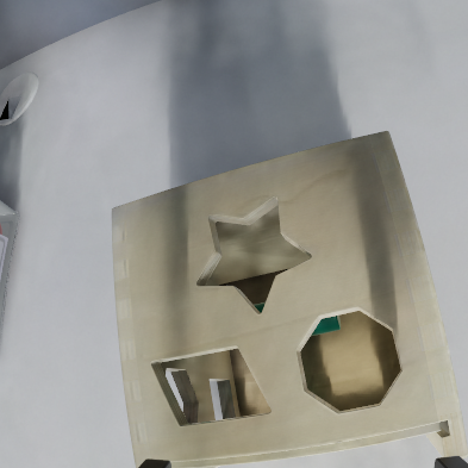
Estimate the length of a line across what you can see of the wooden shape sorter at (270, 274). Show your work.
Actual size ≈ 12.3 cm
Edge pixels: (252, 164), (300, 448)
Size in the image = sqrt((300 - 252)^2 + (448 - 164)^2) = 288 px
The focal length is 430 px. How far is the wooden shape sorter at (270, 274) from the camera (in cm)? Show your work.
Depth = focal length * actual size / size in the image = 430 * 12.3 / 288 = 18.4 cm
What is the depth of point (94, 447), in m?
0.324
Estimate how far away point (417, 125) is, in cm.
32.6
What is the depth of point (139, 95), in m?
0.399
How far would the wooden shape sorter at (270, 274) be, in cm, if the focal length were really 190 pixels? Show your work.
Depth = focal length * actual size / size in the image = 190 * 12.3 / 288 = 8.1 cm
